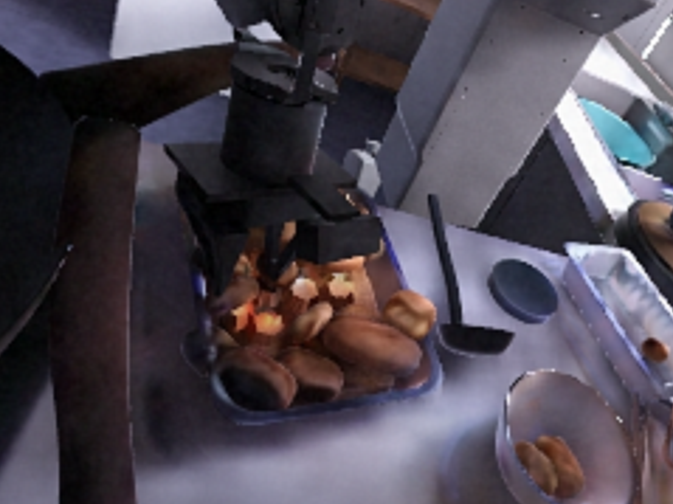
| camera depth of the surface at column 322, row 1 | 298 mm |
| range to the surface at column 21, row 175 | 348 mm |
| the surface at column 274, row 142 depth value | 354 mm |
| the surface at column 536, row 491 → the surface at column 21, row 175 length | 371 mm |
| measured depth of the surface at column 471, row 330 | 477 mm |
